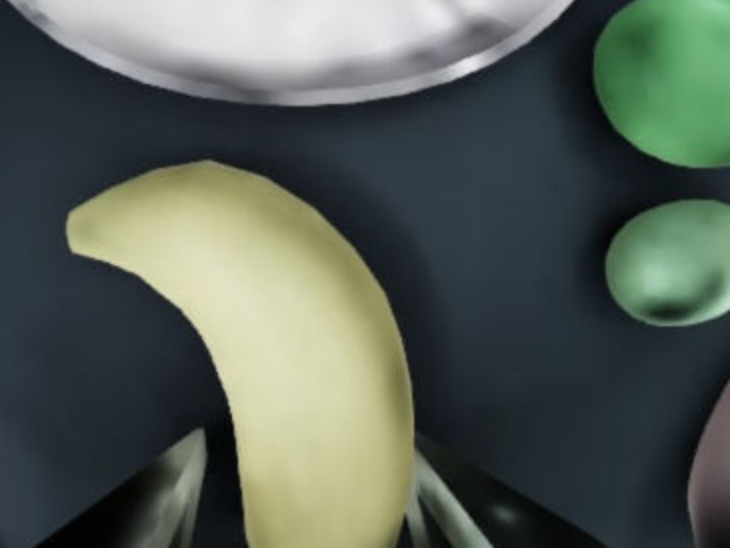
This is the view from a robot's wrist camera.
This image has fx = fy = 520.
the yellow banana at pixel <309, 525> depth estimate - 8.4 centimeters
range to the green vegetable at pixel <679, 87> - 8.4 centimeters
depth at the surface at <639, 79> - 8.6 centimeters
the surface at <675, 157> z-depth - 9.5 centimeters
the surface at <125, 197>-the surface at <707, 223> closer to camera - the surface at <125, 197>
